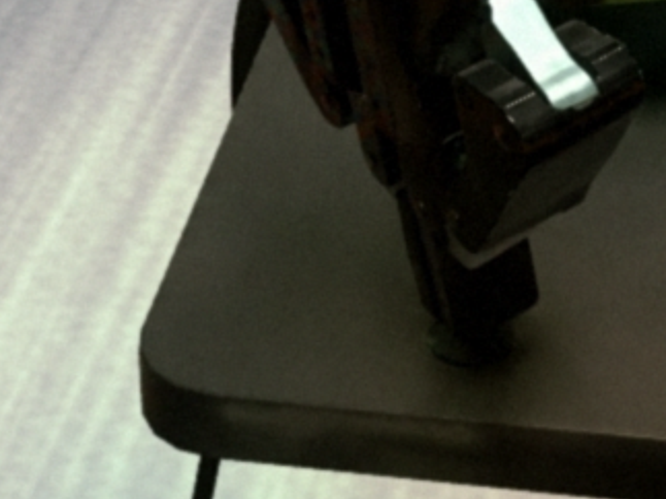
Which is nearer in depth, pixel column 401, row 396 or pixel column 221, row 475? pixel column 401, row 396
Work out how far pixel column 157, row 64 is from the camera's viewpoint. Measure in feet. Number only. 7.8
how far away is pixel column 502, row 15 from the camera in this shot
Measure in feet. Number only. 1.3
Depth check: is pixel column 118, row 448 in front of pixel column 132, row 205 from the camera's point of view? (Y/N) Y.
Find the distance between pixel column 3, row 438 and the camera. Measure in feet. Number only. 6.1
